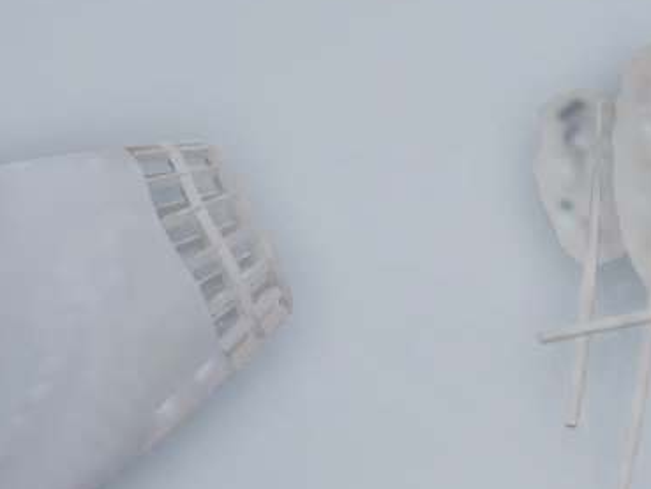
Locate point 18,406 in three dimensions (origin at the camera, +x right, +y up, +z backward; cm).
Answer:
(-3.4, -1.8, -19.1)

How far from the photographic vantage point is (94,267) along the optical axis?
19.3 centimetres

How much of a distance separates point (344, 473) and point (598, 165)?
0.06 m

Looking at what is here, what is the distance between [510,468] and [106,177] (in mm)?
61

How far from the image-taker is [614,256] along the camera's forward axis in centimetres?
22.6

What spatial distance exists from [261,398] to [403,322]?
0.02 meters

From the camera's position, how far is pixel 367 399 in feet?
0.71

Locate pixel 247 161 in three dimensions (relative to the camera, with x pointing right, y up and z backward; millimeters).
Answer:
(-10, 11, -229)

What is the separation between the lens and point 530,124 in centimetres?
23.9

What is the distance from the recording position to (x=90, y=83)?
231 millimetres

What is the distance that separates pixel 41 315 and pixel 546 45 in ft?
0.29

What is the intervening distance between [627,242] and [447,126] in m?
0.03

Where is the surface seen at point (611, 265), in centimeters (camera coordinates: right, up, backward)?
(3.8, -0.3, -23.0)

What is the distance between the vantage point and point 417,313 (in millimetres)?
222

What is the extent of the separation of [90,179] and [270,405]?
0.119 feet

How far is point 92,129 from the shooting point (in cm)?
22.8

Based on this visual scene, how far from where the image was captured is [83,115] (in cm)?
22.8

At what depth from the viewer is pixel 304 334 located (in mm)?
218
